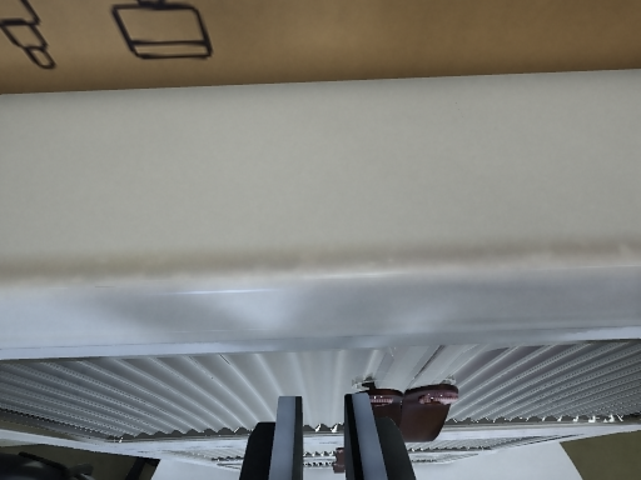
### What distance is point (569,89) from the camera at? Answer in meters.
Depth: 0.079 meters.

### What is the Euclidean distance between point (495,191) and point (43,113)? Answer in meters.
They're about 0.096 meters apart.

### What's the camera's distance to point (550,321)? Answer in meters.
That's 0.065 meters.

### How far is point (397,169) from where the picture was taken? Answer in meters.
Point (397,169) sits about 0.065 meters away.

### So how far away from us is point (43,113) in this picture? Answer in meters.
0.077 meters, roughly.

